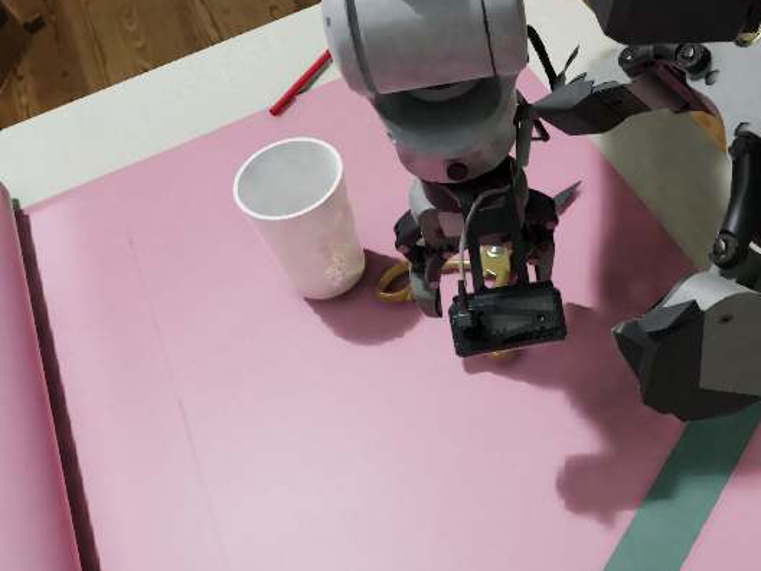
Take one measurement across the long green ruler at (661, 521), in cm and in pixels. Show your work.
True span: about 4.0 cm
Edges: (638, 508), (694, 540)
Span in pixels = sqrt((694 - 638)^2 + (540 - 508)^2) = 64 px
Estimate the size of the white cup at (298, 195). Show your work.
True span: about 12.7 cm
Edges: (266, 147), (356, 282)
Span in pixels = sqrt((356 - 266)^2 + (282 - 147)^2) = 162 px
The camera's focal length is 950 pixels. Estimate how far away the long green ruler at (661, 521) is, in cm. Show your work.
Distance = focal length * true span / span in pixels = 950 * 4.0 / 64 = 59.4 cm
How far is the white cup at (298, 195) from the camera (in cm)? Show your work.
Distance = focal length * true span / span in pixels = 950 * 12.7 / 162 = 74.5 cm
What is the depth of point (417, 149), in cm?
54.1
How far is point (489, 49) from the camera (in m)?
0.487
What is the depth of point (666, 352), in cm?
27.1
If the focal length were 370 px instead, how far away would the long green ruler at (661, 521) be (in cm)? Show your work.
Distance = focal length * true span / span in pixels = 370 * 4.0 / 64 = 23.1 cm
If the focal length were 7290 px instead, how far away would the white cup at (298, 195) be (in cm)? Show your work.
Distance = focal length * true span / span in pixels = 7290 * 12.7 / 162 = 571.5 cm
